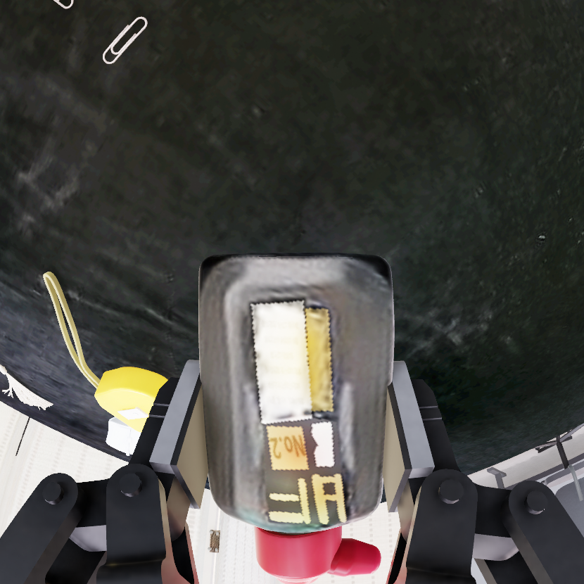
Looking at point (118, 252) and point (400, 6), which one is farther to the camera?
point (118, 252)

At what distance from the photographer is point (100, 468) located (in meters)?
0.662

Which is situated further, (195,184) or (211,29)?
(195,184)

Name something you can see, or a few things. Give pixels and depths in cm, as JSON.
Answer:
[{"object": "tape measure", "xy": [121, 388], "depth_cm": 27.0}, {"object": "bottle", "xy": [312, 468], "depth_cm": 8.5}]

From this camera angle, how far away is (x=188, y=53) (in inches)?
5.32

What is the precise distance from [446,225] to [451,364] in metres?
0.160

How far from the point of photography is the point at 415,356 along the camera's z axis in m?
0.296

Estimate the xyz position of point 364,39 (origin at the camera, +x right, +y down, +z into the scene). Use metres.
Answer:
(0.030, -0.112, 0.132)

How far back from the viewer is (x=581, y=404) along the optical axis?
0.417 meters

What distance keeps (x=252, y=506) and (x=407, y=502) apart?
0.140 ft

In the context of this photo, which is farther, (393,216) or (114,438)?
(114,438)

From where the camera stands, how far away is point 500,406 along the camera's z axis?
0.383 meters

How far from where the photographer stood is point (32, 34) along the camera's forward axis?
4.52 inches

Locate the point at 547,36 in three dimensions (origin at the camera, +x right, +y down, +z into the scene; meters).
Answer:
(0.125, -0.130, 0.117)

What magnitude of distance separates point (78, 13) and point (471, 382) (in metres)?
0.424

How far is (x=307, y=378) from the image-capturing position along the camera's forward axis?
0.276 ft

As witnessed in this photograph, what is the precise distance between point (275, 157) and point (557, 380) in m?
0.414

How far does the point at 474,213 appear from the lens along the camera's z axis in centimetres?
19.6
